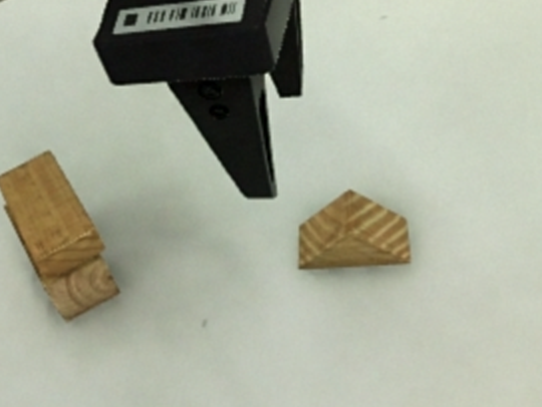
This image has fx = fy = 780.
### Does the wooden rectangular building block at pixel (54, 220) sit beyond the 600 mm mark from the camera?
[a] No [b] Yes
a

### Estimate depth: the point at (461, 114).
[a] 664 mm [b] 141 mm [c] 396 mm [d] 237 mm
c

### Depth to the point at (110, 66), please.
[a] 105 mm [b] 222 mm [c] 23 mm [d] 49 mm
b

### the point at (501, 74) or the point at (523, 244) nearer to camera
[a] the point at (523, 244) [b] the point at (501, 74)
a

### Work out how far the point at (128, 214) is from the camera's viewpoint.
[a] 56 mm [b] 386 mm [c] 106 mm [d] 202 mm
b

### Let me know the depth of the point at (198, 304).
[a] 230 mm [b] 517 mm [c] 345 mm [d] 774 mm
c

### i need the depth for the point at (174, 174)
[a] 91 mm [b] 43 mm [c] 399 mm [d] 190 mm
c

